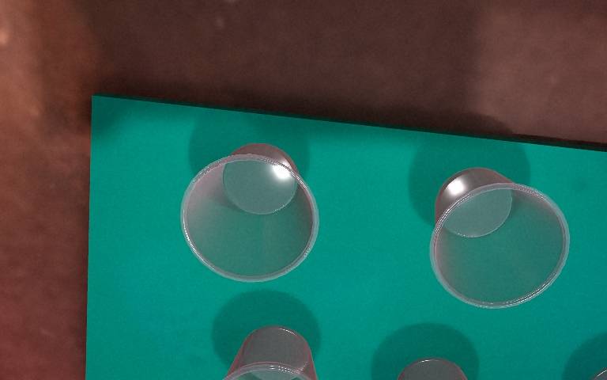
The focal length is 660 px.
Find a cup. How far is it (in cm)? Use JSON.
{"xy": [514, 240], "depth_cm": 22.2}
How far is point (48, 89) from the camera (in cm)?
22.6
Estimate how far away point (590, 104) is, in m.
0.223
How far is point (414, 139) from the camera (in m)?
0.222
